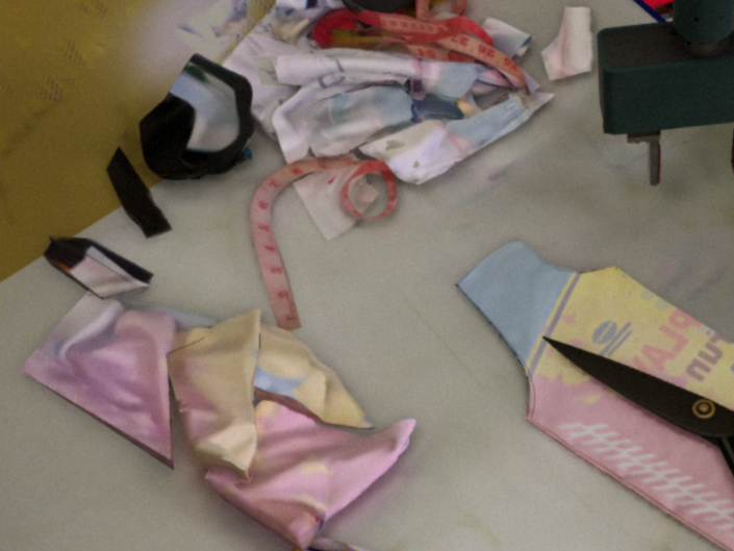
I need to know: is the spot at x=352, y=504 nearer the camera than the pale pinkish offcut at pixel x=574, y=55 is? (Y/N)
Y
If I'm looking through this camera, how far away is the spot at x=301, y=439?
1.42 m
What distance separates the crumpled white scraps at pixel x=308, y=6 from the camera?
1.66 m
